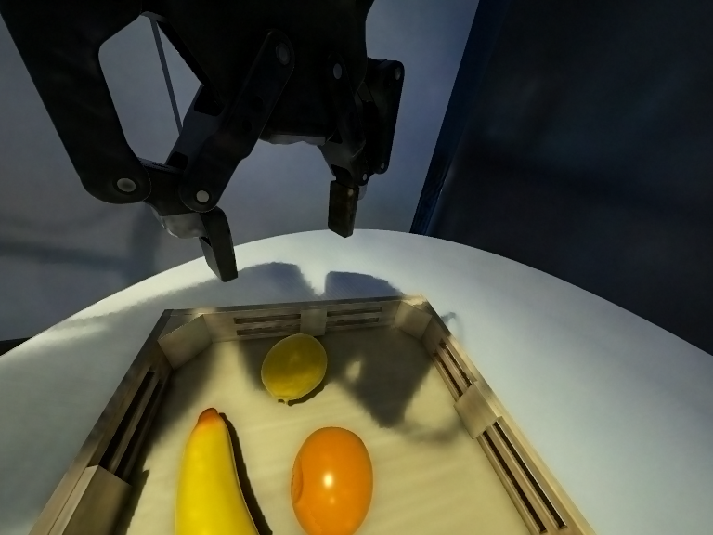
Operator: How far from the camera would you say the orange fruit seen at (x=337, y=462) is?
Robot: about 14.2 centimetres
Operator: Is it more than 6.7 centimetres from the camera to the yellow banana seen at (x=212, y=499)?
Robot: yes
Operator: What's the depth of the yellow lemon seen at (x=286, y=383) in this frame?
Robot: about 18.7 centimetres
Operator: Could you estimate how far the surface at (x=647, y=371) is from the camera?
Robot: about 32.3 centimetres
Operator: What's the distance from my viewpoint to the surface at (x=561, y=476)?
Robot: about 20.0 centimetres
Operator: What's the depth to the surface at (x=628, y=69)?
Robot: about 53.9 centimetres
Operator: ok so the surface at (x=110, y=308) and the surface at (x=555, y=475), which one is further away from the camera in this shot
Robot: the surface at (x=110, y=308)
